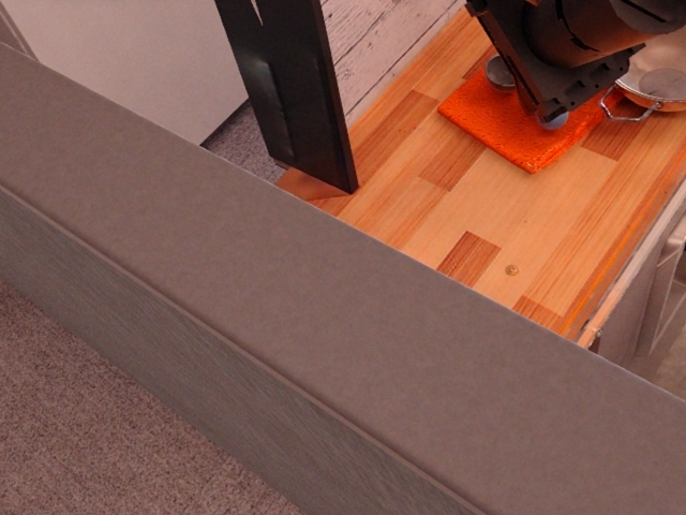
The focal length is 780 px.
Query: Find the depth of pixel (498, 123). (Unit: millimeters) Answer in JSON.
Result: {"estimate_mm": 605}
Query: pixel (91, 181) further than 400mm from cam
Answer in JSON.
Result: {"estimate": false}
Query: How far from the camera would you say pixel (304, 243) is? (Unit: millimeters) Answer in JSON.
Result: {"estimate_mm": 263}
